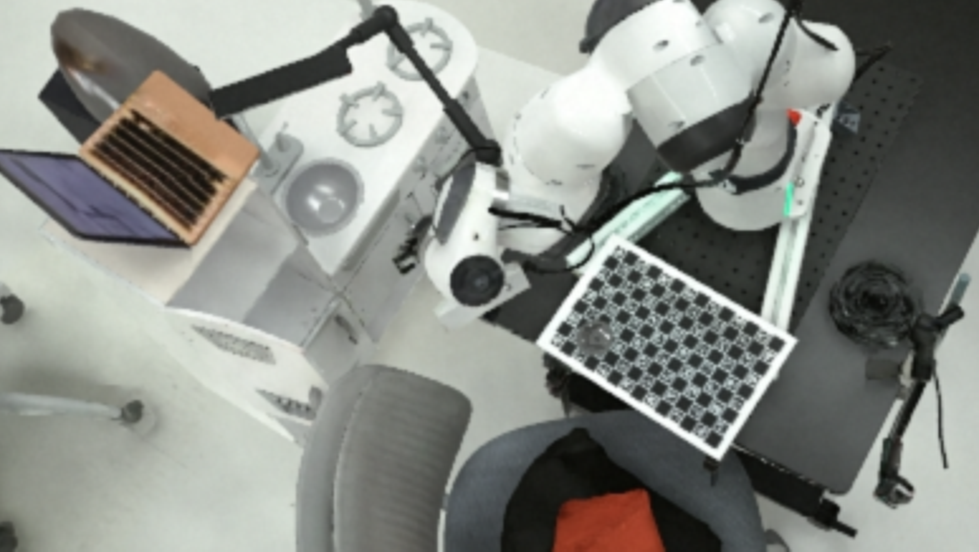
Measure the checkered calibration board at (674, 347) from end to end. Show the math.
Physical span ~ 30.2 cm
Edge pixels: (577, 286), (758, 400)
Apparent span = sqrt((758 - 577)**2 + (400 - 286)**2) = 214 px
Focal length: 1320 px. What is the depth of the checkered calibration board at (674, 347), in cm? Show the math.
Distance from the camera = focal length * physical span / apparent span = 1320 * 30.2 / 214 = 186.3 cm
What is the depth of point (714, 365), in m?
1.82
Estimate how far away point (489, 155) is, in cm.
184.5
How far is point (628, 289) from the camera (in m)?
1.90
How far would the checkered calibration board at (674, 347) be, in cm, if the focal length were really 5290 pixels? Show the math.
Distance from the camera = focal length * physical span / apparent span = 5290 * 30.2 / 214 = 746.5 cm
